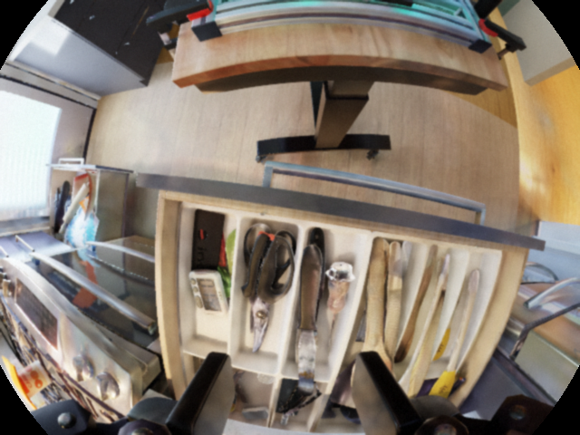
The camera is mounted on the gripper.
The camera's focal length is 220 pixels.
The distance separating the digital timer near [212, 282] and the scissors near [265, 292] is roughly 3.5 inches.
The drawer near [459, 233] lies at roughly 8.7 inches from the camera.
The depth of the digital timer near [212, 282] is 13.3 inches.
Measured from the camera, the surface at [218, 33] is 9.8 inches away.
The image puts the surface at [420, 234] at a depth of 9.9 inches.
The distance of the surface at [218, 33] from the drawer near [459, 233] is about 17.3 inches.
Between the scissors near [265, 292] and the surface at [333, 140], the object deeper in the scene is the surface at [333, 140].
